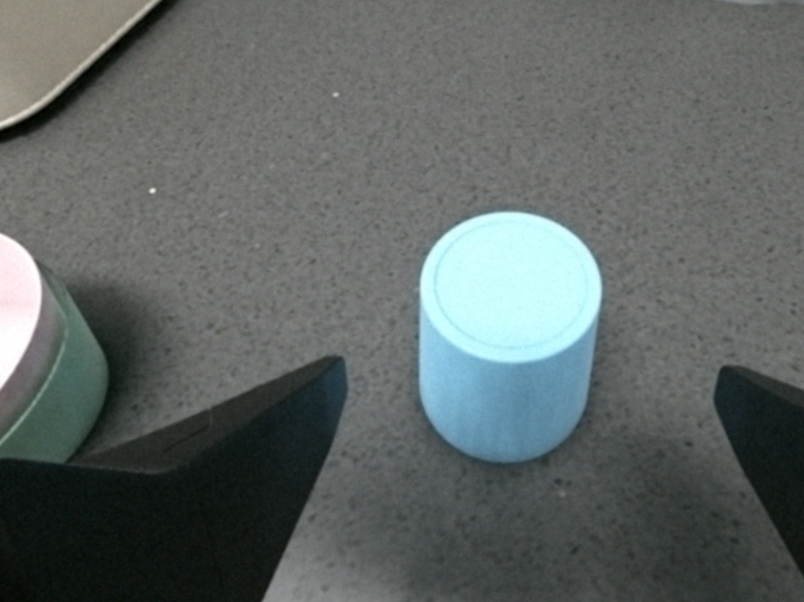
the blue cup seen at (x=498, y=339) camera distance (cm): 13
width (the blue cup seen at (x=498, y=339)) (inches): 2
